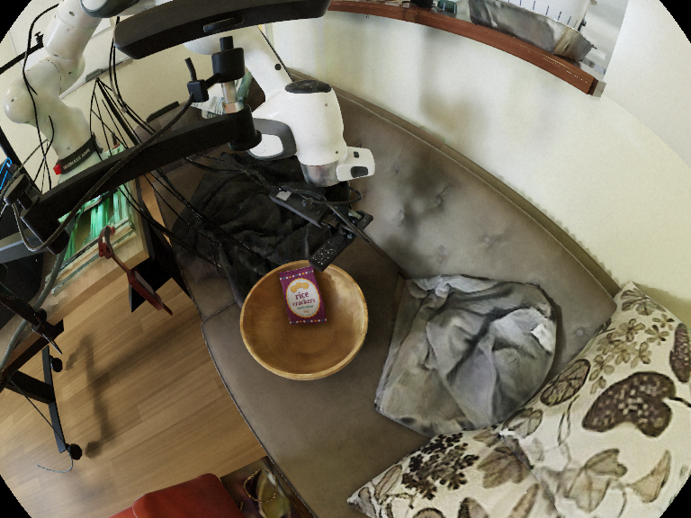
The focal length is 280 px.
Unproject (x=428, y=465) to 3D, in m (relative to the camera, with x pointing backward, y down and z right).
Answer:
(-0.427, 0.402, 0.162)

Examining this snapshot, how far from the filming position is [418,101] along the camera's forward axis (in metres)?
0.74

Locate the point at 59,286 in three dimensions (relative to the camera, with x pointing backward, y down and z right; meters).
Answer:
(-0.389, 0.061, -0.634)

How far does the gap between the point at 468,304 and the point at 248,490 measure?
2.525 ft

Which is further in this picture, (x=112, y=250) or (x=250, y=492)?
(x=250, y=492)

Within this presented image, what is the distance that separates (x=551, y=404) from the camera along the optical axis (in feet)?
1.19

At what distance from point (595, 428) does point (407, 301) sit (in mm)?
550

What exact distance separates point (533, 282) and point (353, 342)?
0.44 meters

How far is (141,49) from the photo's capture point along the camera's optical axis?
0.13 meters

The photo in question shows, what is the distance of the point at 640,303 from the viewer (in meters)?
0.34

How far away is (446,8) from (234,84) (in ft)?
2.53

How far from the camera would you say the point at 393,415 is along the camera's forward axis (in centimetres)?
54.6

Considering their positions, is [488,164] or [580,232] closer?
[580,232]

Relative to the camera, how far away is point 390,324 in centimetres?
70.5

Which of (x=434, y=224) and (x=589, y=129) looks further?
(x=434, y=224)

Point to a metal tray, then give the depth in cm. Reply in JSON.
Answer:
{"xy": [524, 22], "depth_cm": 30.7}

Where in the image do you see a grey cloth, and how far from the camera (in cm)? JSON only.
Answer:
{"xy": [477, 335], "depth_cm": 55.8}

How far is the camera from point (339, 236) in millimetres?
636

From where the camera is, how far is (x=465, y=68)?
1.799 ft
